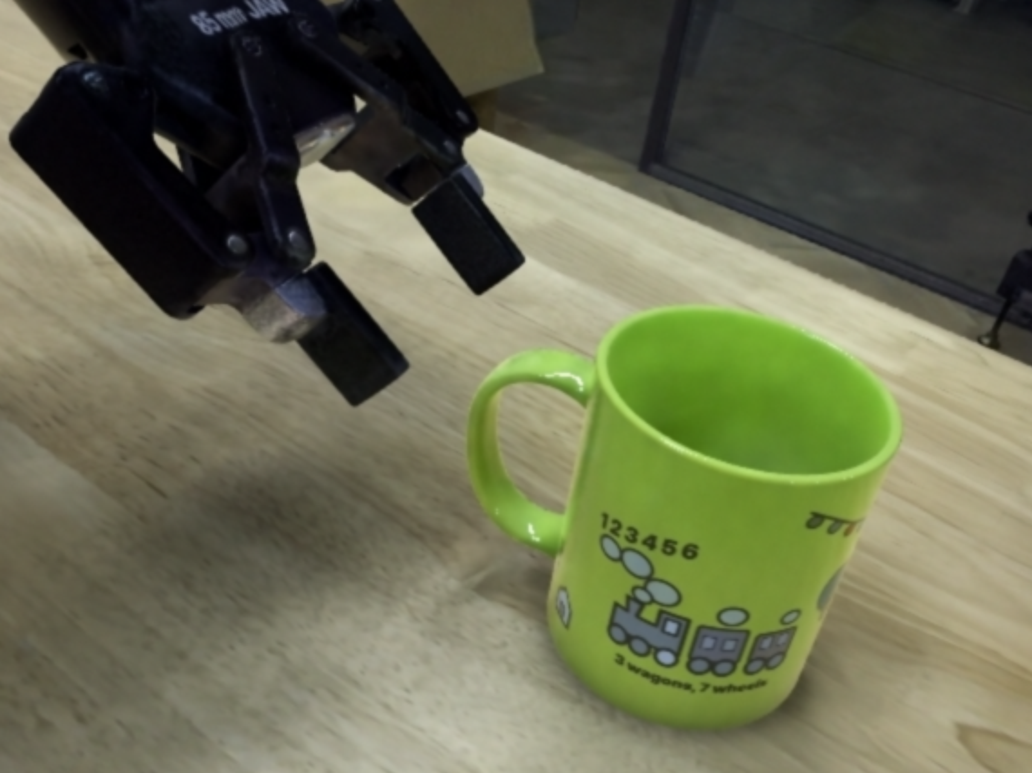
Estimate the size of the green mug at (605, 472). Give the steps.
Physical size: about 11.9 cm
Opposite edges: (469, 413), (841, 575)
Size in the image = sqrt((841 - 469)^2 + (575 - 413)^2) = 406 px
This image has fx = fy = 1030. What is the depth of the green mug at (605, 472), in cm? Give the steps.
Depth = focal length * physical size / size in the image = 1030 * 11.9 / 406 = 30.2 cm
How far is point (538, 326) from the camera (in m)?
0.477
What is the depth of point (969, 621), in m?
0.361
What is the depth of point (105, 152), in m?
0.234
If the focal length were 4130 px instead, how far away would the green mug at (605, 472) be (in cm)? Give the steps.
Depth = focal length * physical size / size in the image = 4130 * 11.9 / 406 = 121.1 cm
